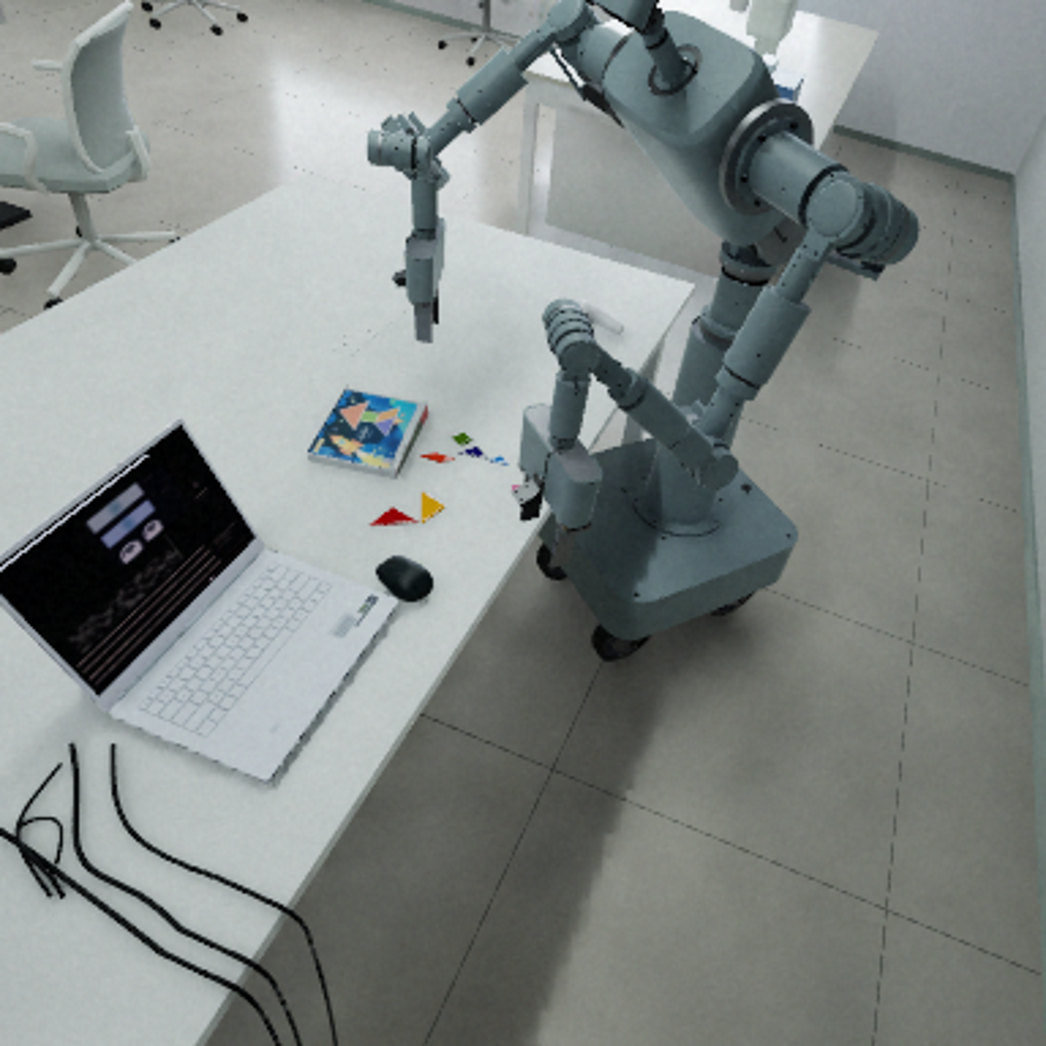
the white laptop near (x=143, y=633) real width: 40 cm.
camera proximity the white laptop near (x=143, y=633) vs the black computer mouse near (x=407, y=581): The white laptop.
